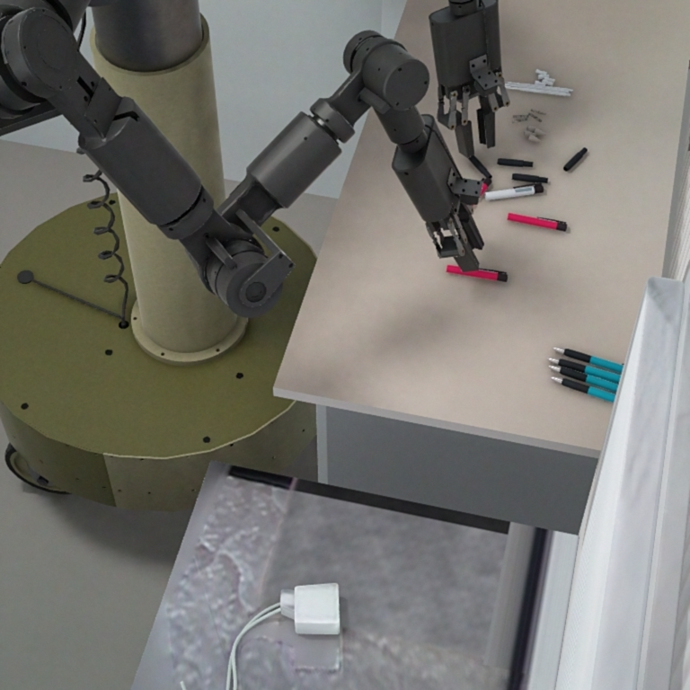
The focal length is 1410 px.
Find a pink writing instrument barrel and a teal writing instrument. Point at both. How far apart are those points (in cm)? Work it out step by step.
Pink writing instrument barrel: at (492, 277), depth: about 187.7 cm
Teal writing instrument: at (595, 380), depth: about 177.3 cm
Difference across the image: about 17.9 cm
Depth difference = 187.7 - 177.3 = 10.4 cm
Straight-line distance = sqrt(difference across the image^2 + depth difference^2) = sqrt(17.9^2 + 10.4^2) = 20.7 cm
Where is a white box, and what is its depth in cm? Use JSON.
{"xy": [315, 615], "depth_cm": 173.5}
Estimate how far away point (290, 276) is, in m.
2.389
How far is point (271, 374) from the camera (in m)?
2.267
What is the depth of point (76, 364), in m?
2.279
